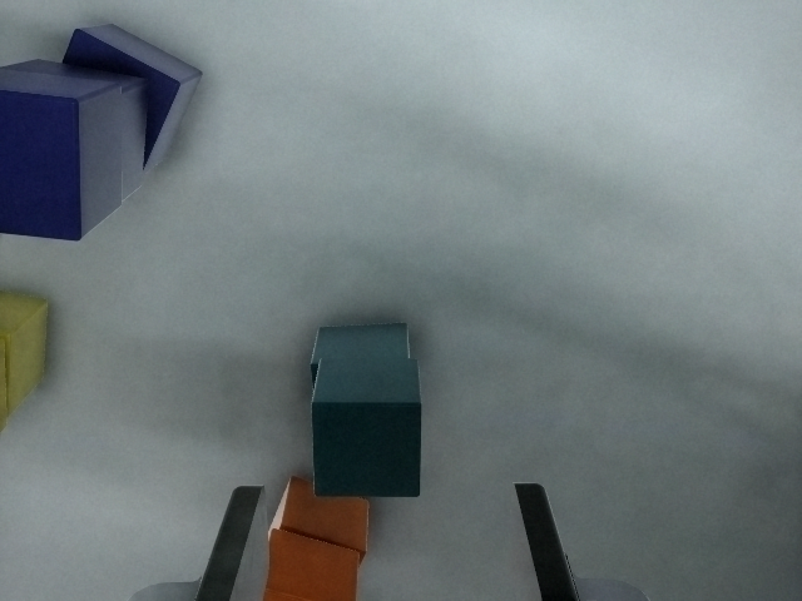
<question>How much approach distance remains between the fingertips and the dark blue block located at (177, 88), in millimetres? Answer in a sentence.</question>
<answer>For the fingertips to be even with the dark blue block located at (177, 88), the arm must advance 46 mm.</answer>
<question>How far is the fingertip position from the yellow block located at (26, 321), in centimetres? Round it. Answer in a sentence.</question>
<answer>The yellow block located at (26, 321) sits 11 cm from the gripper's fingertips.</answer>
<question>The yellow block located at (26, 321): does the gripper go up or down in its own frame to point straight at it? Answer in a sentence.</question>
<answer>For pointing at the yellow block located at (26, 321), the required vertical shift in the gripper's own frame is up.</answer>
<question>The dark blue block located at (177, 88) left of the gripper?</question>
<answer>yes</answer>
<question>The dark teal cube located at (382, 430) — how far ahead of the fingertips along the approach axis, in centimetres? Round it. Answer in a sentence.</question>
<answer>In the pointing direction, the distance still to close between the jaws and the dark teal cube located at (382, 430) is 2 cm.</answer>
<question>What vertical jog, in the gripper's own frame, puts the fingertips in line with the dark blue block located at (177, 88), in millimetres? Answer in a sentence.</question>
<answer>The TCP, moving up or down in the gripper frame to center on the dark blue block located at (177, 88), needs to go 83 mm up.</answer>
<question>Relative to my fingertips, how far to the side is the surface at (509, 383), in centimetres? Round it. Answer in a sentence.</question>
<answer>Centering the tool tip on the surface at (509, 383) calls for a sideways translation of 3 cm to the right.</answer>
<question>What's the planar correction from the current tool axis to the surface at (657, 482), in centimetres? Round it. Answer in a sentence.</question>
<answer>To line the gripper up with the surface at (657, 482) in its own frame, it should move 8 cm to the right and 4 cm down.</answer>
